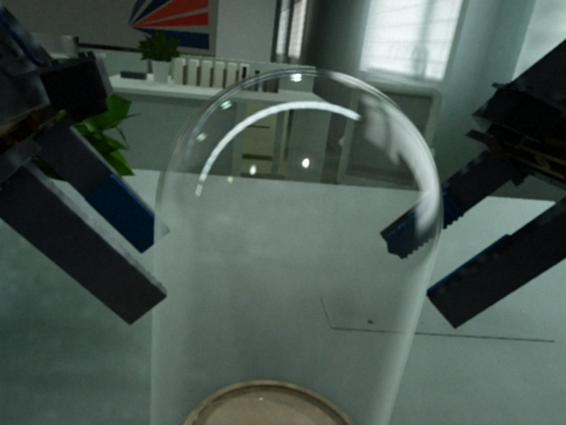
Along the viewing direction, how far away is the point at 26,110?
I'd say 16.0 cm.
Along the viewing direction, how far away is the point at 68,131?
I'd say 21.9 cm.
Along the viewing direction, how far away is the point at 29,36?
I'd say 22.6 cm.
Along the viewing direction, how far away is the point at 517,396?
I'd say 48.2 cm.
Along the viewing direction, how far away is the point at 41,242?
I'd say 16.5 cm.
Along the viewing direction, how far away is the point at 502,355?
I'd say 54.8 cm.
